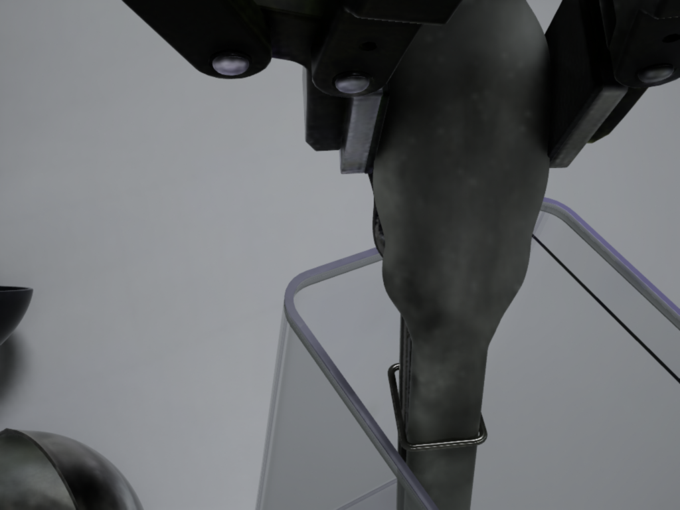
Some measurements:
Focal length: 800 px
1. camera-to-surface at x=412, y=449 minus camera-to-surface at x=459, y=222, in inches? Reply in plain English.
The surface at x=412, y=449 sits 1.0 inches further back.
2. Compared with the surface at x=397, y=109, is the surface at x=357, y=28 farther from the camera?
no
3. From where this photo was taken, how far away is the surface at x=411, y=50, in inches? Reply in plain English.
About 5.8 inches from the camera.
